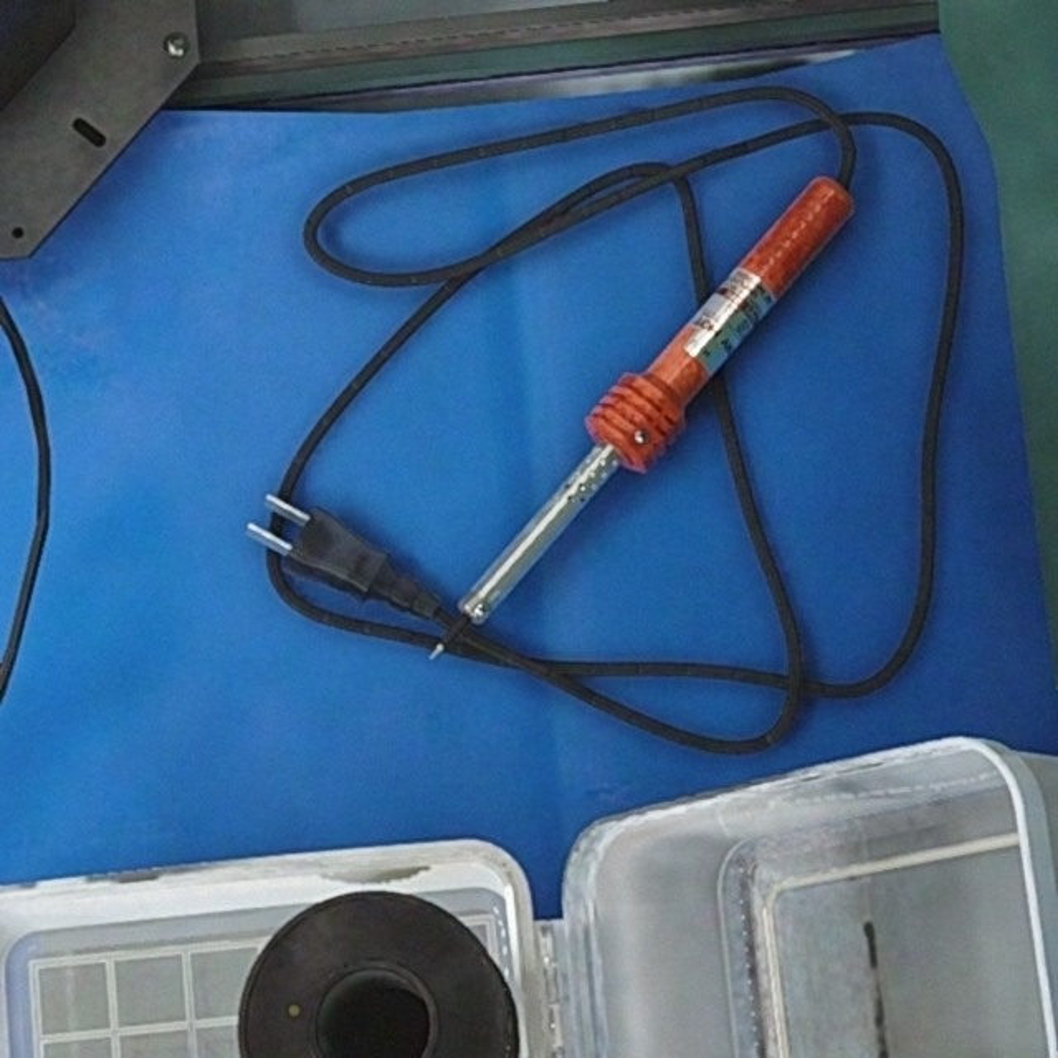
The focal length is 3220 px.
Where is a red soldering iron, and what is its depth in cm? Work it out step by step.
Pixel: (620, 427)
Endpoints: (434, 657), (839, 185)
Size in pixels = √((839 − 434)² + (657 − 185)²) = 622 px
Real size ≈ 20.5 cm
Distance = focal length × real size ÷ size in pixels = 3220 × 20.5 ÷ 622 = 106.1 cm
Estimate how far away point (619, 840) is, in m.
0.961
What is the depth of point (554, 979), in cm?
94.9
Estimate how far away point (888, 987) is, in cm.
94.8
